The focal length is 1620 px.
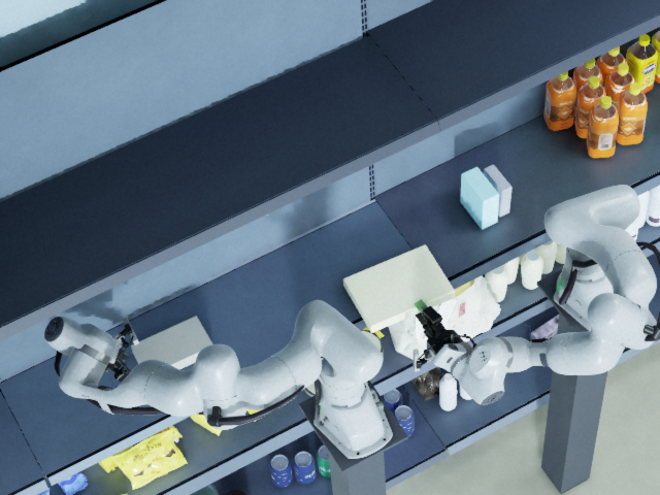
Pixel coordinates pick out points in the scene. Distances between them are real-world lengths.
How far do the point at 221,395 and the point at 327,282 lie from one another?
30.71 inches

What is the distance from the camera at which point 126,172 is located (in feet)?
12.93

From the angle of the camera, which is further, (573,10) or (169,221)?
(573,10)

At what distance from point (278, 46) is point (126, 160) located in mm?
473

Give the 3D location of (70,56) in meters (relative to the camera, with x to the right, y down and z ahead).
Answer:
(-0.590, -0.435, 3.694)

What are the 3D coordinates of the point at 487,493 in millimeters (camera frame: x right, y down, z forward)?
(514, 804, 5314)

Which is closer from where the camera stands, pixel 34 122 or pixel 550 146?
pixel 34 122

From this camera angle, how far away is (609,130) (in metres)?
4.67

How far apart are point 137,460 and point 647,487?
173.4 cm

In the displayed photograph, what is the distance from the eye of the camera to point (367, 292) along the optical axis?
4.50 m

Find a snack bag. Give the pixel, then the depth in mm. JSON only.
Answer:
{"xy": [163, 455], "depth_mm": 4627}

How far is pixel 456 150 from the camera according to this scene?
15.716 ft

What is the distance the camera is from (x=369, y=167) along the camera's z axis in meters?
4.63

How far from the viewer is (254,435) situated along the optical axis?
4731 millimetres

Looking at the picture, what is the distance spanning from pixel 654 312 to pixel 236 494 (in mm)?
1555

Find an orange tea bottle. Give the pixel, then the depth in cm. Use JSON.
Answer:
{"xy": [605, 133], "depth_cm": 468.3}

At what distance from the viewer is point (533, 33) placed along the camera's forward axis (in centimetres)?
413.9

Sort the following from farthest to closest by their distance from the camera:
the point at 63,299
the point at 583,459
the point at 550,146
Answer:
the point at 583,459
the point at 550,146
the point at 63,299

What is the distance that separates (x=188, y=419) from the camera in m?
4.77
